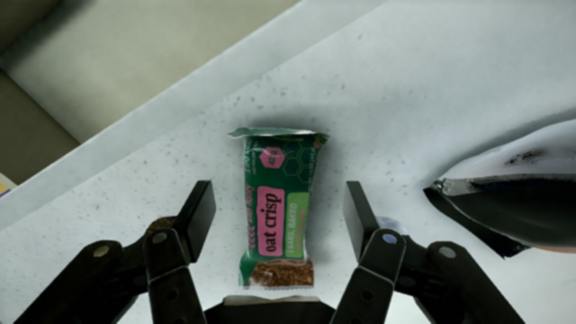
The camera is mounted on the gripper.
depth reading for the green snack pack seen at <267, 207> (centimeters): 15.0
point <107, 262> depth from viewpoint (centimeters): 8.5
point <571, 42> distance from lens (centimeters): 12.2
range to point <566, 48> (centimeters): 12.3
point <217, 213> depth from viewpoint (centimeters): 18.3
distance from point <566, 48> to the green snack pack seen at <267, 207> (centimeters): 17.4
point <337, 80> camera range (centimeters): 13.4
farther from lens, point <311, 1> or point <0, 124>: point <0, 124>
